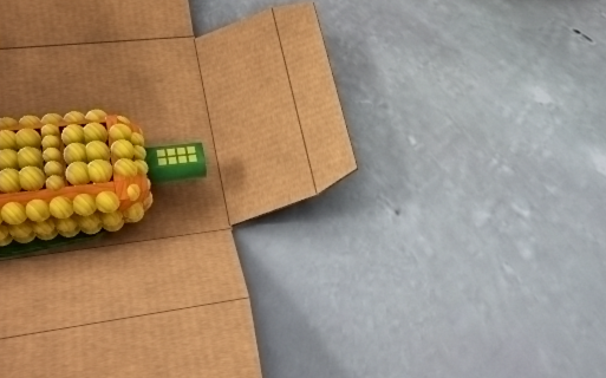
Question: What distance separates the point at column 112, row 57 from the point at column 379, row 134?
a: 19.1 cm b: 11.3 cm
Answer: a

Question: Estimate the distance from the camera to the point at column 551, row 228.
a: 54.5 cm b: 90.0 cm c: 148.4 cm d: 244.9 cm
Answer: a

Question: Given 100 cm, is the point at column 190, row 32 nearer the camera than that?
a: Yes b: No
Answer: a

Question: How far is the point at column 523, row 278 from where the picture was taken?
a: 34.5 cm b: 52.4 cm c: 79.7 cm d: 22.7 cm
Answer: b

Question: The point at column 523, row 278 is how far from the point at column 121, row 313?
a: 39.6 cm b: 17.3 cm c: 11.5 cm d: 26.2 cm
Answer: d

Question: Estimate the distance from the camera to the point at column 379, row 134.
a: 56.7 cm b: 30.5 cm
Answer: a

